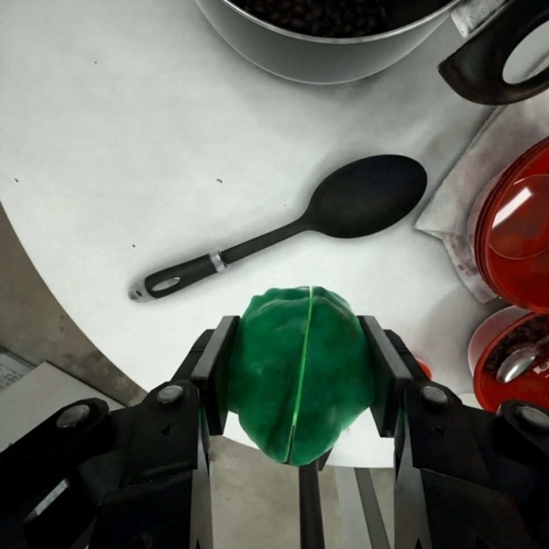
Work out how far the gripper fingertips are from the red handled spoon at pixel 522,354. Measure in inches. 14.6
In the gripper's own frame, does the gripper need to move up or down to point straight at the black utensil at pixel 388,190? up
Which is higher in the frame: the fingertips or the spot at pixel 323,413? the fingertips
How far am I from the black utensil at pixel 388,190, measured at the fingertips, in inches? 8.1
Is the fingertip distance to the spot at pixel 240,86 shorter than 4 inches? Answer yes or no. no
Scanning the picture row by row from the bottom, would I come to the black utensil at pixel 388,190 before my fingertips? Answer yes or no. no
